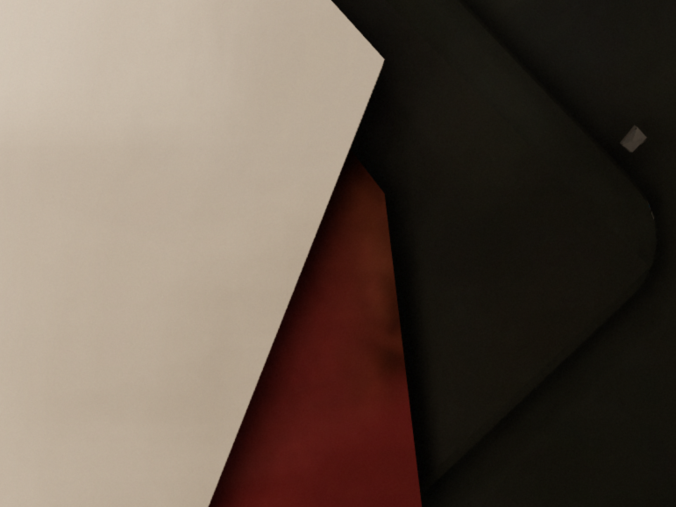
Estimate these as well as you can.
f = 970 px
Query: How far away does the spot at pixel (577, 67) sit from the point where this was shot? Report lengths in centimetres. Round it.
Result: Approximately 15 cm.
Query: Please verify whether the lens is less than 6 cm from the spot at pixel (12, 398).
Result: Nope.
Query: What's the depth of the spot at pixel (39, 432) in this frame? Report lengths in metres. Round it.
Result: 0.13 m from the camera.
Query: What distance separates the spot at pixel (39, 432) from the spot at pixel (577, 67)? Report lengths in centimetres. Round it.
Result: approx 10 cm
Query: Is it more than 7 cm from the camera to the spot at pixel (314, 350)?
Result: Yep.
